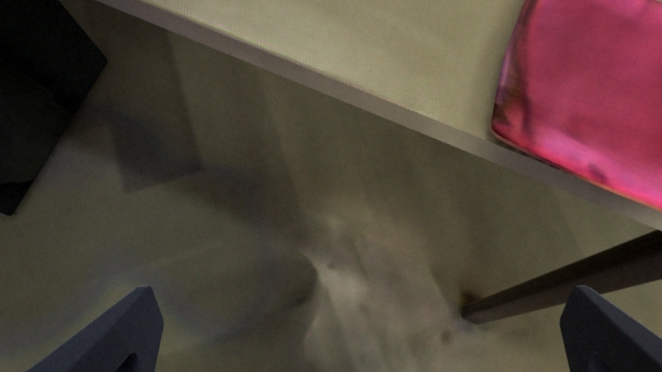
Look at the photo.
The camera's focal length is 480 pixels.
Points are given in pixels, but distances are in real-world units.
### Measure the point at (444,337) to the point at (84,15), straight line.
118.2 cm

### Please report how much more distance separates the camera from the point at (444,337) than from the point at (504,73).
67.3 cm

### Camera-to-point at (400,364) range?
96.7 cm

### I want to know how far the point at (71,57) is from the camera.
110.4 cm

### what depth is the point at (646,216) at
30.3 cm

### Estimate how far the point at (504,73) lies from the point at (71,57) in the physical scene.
107.1 cm

